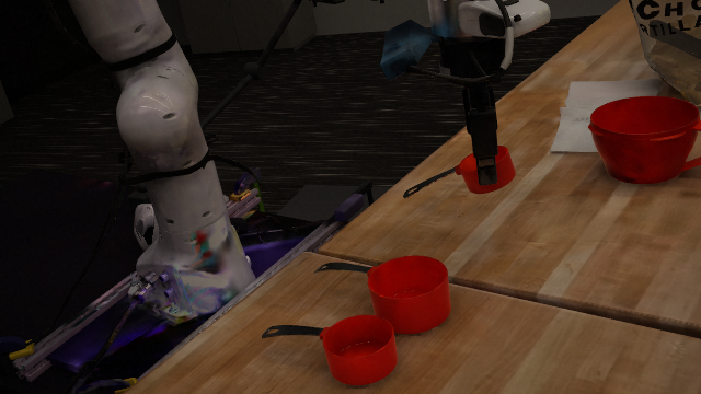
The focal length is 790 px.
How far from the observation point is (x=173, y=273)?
123.9 centimetres

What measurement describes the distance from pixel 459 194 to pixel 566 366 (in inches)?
15.98

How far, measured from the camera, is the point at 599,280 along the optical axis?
875 millimetres

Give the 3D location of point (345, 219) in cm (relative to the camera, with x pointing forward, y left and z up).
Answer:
(142.4, 0.9, -4.0)

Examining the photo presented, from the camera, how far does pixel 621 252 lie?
0.92 m

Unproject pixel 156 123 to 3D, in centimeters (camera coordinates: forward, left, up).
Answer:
(105.6, 25.9, 9.9)

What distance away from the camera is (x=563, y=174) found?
1.12 m

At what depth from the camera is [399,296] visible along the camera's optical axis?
91.0 cm

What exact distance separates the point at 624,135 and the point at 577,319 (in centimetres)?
30.8

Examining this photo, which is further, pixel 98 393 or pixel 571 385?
pixel 98 393

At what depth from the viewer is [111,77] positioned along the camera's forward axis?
1.16m

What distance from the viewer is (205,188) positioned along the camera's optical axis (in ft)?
3.93

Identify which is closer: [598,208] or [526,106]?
[598,208]

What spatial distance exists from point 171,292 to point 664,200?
0.75 m

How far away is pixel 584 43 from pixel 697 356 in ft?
3.42

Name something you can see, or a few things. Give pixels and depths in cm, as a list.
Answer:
- red bowl [661, 148]: 101.0 cm
- measuring cup [504, 170]: 92.5 cm
- large red scoop [400, 302]: 82.5 cm

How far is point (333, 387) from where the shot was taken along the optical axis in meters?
0.79

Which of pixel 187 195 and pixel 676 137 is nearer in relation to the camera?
pixel 676 137
